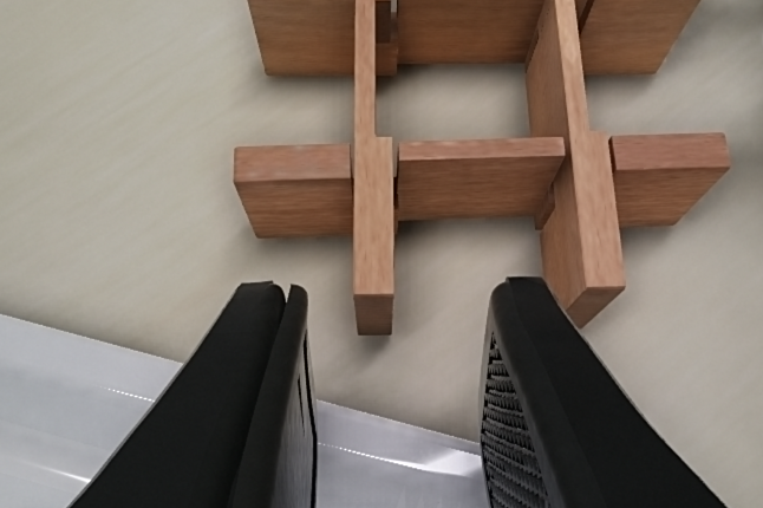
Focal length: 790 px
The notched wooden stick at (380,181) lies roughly 1.2 inches from the fingertips.
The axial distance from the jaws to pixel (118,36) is 3.1 inches.
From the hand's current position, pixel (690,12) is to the right.
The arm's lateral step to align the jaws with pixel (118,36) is 2.1 inches to the left.
